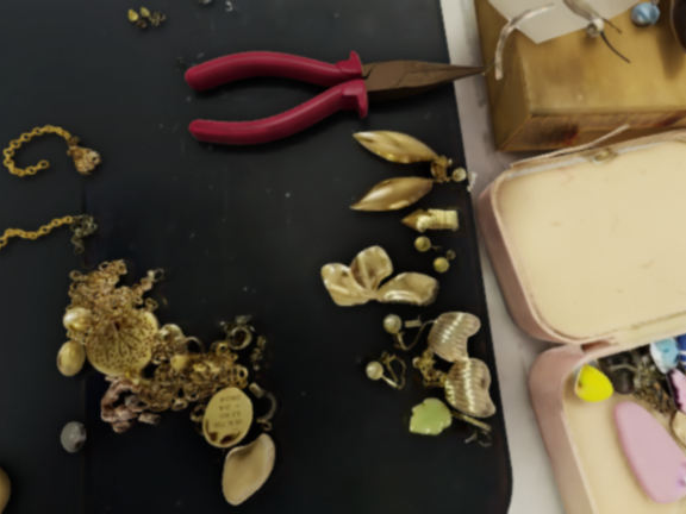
depth at the round gold pendant seen at [113, 339]:
15 centimeters
nearest to cam (the ribbed earring seen at [475, 400]|the long drop earring seen at [417, 188]):
the ribbed earring
camera-to-pink handled pliers seen at [348, 92] distance:
15 centimeters
sensor-to-spot at [644, 452] distance:
14 centimeters
more distant of the spot at [490, 305] / the spot at [471, 218]:
the spot at [490, 305]
the spot at [282, 108] camera depth:
17 centimeters
3D dist the spot at [528, 202] to the spot at [282, 108]:
15 centimeters
